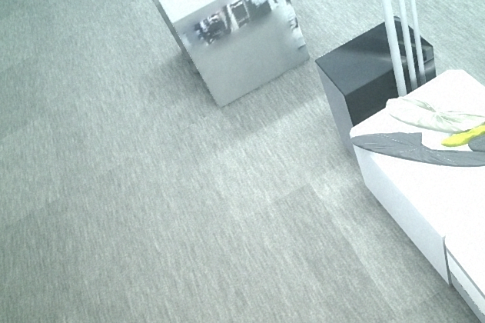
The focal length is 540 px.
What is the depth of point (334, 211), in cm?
309.1
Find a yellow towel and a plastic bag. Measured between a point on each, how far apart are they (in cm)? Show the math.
Yellow towel: at (451, 141), depth ≈ 240.0 cm
Plastic bag: at (396, 109), depth ≈ 259.2 cm
Offset in the image plane ≈ 26.3 cm
Depth offset = 259.2 - 240.0 = 19.2 cm
Straight-line distance = sqrt(offset in the image plane^2 + depth offset^2) = sqrt(26.3^2 + 19.2^2) = 32.6 cm
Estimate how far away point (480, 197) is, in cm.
223.8
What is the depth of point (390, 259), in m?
2.814
